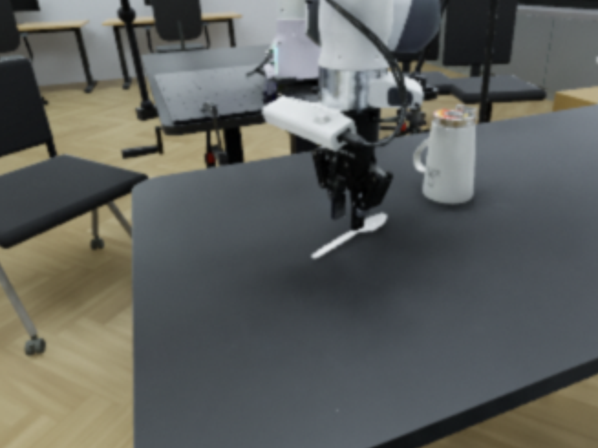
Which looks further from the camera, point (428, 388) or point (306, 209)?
point (306, 209)

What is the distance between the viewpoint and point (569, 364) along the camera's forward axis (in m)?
0.45

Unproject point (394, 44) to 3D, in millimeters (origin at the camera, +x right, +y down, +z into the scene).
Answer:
(130, -244, 604)

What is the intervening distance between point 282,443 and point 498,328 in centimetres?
25.8

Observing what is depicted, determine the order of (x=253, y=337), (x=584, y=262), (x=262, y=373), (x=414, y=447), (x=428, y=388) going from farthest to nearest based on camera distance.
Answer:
1. (x=584, y=262)
2. (x=253, y=337)
3. (x=262, y=373)
4. (x=428, y=388)
5. (x=414, y=447)

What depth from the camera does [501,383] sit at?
1.438 ft

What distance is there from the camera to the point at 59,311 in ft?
5.99

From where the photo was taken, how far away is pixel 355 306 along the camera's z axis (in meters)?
0.55

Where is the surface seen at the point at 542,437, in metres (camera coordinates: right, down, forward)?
(0.632, 0.549, 1.208)

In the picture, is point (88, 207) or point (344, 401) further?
point (88, 207)

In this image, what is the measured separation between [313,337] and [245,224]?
283 millimetres

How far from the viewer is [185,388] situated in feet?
1.53

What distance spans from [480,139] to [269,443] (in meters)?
0.85

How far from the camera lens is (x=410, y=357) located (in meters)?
0.47

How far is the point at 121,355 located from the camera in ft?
5.24

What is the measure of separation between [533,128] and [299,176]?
0.61m

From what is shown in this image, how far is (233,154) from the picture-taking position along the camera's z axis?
7.318 ft
